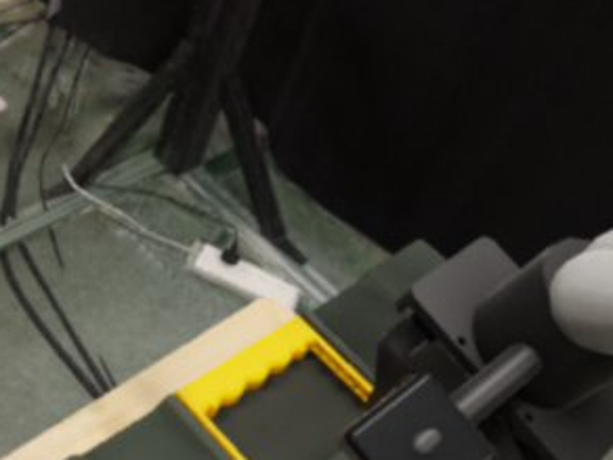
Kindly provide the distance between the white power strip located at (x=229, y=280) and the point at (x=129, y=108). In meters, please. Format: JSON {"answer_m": 0.41}
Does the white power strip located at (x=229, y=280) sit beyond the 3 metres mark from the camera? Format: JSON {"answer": false}
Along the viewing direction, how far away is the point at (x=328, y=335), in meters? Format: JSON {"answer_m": 0.59}
